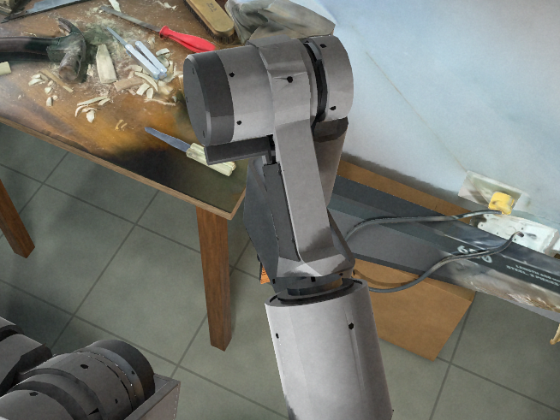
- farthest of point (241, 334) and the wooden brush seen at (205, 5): point (241, 334)
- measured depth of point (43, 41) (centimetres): 125
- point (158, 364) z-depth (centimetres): 172
